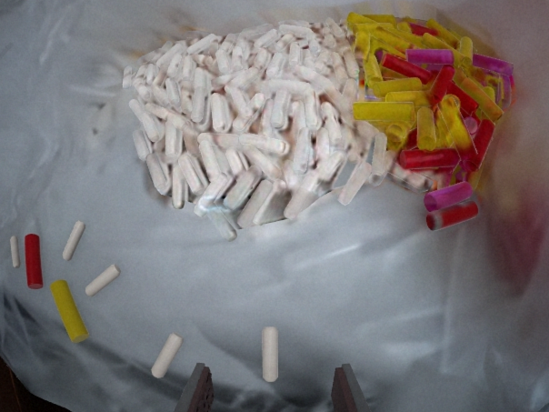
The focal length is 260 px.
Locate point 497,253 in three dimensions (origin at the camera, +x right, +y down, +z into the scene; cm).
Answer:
(17.2, 3.7, 14.3)

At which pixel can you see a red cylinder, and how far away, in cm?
(407, 161), 15.7 cm

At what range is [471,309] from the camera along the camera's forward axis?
0.436 ft

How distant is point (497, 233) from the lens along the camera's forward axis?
147 mm

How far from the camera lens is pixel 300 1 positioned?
19.3cm

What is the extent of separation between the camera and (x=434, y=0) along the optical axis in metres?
0.181

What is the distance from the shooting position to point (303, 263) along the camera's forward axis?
0.498ft

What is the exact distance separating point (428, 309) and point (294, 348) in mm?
89

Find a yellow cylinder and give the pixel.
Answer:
(405, 115)

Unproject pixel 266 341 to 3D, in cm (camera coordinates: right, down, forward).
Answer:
(-0.4, 7.4, 12.7)

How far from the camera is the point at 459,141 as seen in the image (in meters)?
0.141

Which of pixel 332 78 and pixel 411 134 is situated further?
pixel 332 78

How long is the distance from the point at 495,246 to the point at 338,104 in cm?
17.0

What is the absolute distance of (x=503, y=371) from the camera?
0.333 ft

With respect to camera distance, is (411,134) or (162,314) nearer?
(162,314)

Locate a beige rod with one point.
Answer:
[238,194]

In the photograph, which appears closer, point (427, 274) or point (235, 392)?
point (235, 392)

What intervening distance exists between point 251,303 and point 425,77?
0.225 meters

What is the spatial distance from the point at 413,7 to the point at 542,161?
214 millimetres

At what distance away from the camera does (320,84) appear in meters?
0.188
